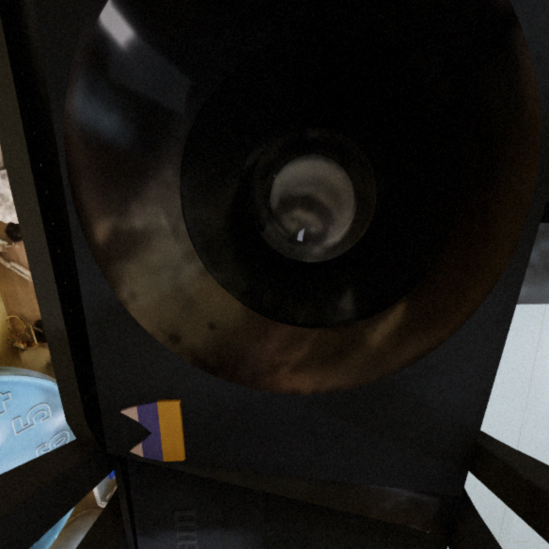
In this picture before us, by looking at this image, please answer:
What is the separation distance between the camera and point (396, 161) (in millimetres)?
72

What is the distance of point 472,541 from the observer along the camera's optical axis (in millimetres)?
64

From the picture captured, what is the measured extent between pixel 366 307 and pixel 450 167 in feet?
0.131

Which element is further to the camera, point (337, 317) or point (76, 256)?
point (337, 317)

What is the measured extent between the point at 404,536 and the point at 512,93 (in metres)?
0.114

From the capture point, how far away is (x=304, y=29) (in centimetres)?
6.0

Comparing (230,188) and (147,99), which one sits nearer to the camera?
(147,99)

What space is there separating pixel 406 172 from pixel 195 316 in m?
0.066

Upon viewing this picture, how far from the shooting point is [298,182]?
0.075 metres

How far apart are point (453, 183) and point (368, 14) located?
4.0 centimetres

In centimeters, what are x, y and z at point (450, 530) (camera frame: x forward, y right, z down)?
(6.9, 5.3, 7.8)

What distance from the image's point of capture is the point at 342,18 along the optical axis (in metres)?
0.058

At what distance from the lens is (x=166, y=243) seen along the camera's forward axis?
0.064 m

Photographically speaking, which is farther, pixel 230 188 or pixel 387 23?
pixel 230 188

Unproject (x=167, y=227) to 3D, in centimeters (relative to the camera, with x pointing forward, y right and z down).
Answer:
(6.5, -2.5, -1.0)

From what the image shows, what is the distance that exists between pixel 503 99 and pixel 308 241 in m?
0.051

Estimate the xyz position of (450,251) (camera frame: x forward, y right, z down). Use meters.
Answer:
(0.064, 0.045, -0.005)

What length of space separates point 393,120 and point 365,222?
25mm

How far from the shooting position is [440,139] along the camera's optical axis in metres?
0.062

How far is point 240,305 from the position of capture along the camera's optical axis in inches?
2.84

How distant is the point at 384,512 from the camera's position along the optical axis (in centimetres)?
6.5
